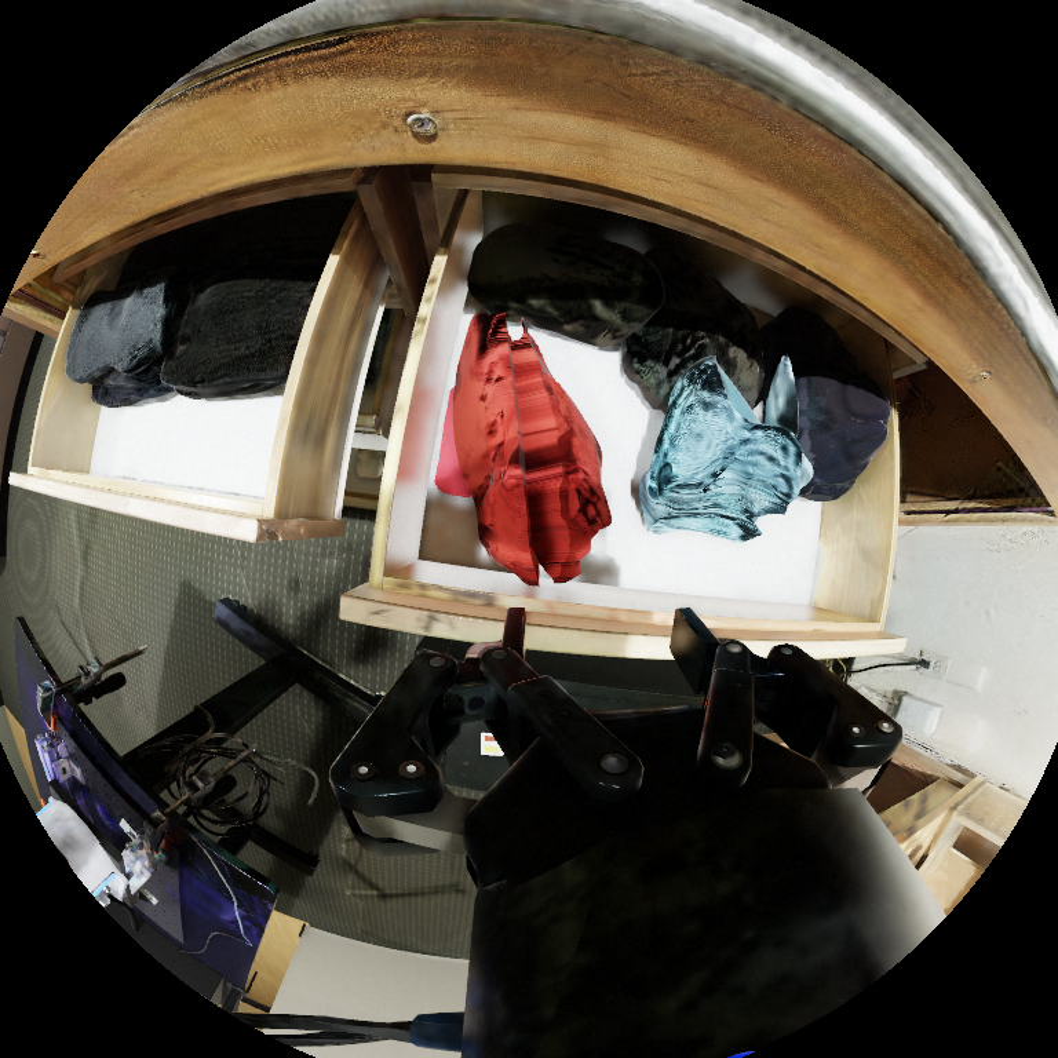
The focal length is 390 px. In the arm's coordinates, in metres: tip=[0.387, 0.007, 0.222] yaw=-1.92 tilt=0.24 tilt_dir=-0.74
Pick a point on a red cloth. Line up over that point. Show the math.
Red cloth: at (528, 412)
Where the gripper would land: (543, 567)
Offset right in the image ≈ -0.018 m
Offset up in the image ≈ 0.152 m
Image right, in the arm's axes = (cos(yaw), sin(yaw)) = (cos(-1.92), sin(-1.92)) = (-0.342, -0.940)
Image up, in the arm's axes = (-sin(yaw), cos(yaw)) = (0.940, -0.342)
Move = offset right · image right + offset up · image up = -0.018 · (-0.342, -0.940) + 0.152 · (0.940, -0.342) = (0.149, -0.035) m
Goal = tip + move = (0.387, 0.007) + (0.149, -0.035) = (0.536, -0.028) m
Length of the move = √(0.149² + (-0.035)²) = 0.153 m
Lined up to begin with (within 0.02 m)? 0.153 ≥ 0.02, so no
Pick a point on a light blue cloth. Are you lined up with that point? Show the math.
Light blue cloth: at (711, 484)
Where the gripper would land: (543, 567)
Offset right in the image ≈ 0.176 m
Offset up in the image ≈ 0.090 m
Image right, in the arm's axes = (cos(yaw), sin(yaw)) = (cos(-1.92), sin(-1.92)) = (-0.342, -0.940)
Image up, in the arm's axes = (-sin(yaw), cos(yaw)) = (0.940, -0.342)
Move = offset right · image right + offset up · image up = 0.176 · (-0.342, -0.940) + 0.090 · (0.940, -0.342) = (0.024, -0.196) m
Goal = tip + move = (0.387, 0.007) + (0.024, -0.196) = (0.411, -0.189) m
Length of the move = √(0.024² + (-0.196)²) = 0.197 m
Lined up (within 0.02 m)? 0.197 ≥ 0.02, so no
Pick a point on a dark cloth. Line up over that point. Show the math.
Dark cloth: at (553, 295)
Where the gripper would land: (543, 567)
Offset right in the image ≈ 0.004 m
Offset up in the image ≈ 0.288 m
Image right, in the arm's axes = (cos(yaw), sin(yaw)) = (cos(-1.92), sin(-1.92)) = (-0.342, -0.940)
Image up, in the arm's axes = (-sin(yaw), cos(yaw)) = (0.940, -0.342)
Move = offset right · image right + offset up · image up = 0.004 · (-0.342, -0.940) + 0.288 · (0.940, -0.342) = (0.269, -0.102) m
Goal = tip + move = (0.387, 0.007) + (0.269, -0.102) = (0.656, -0.095) m
Length of the move = √(0.269² + (-0.102)²) = 0.288 m
Lined up to begin with (within 0.02 m)? 0.288 ≥ 0.02, so no
